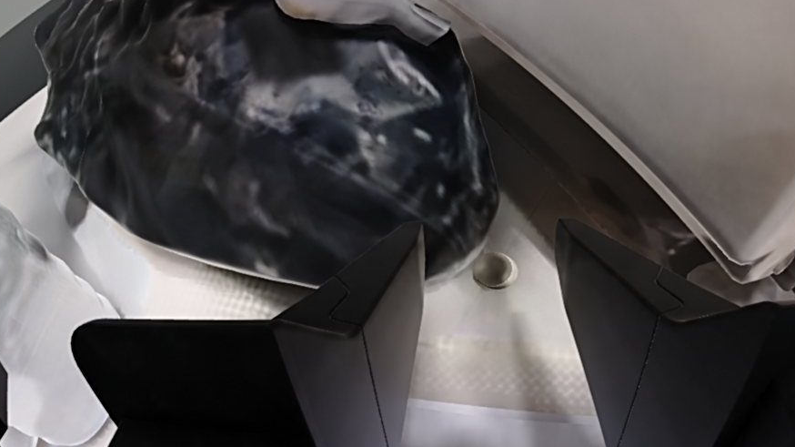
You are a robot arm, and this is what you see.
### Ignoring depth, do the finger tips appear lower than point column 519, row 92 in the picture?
yes

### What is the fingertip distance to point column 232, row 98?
10.5 centimeters

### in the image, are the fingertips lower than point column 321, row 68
yes

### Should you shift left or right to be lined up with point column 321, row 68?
left

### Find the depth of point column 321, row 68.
15.3 centimeters

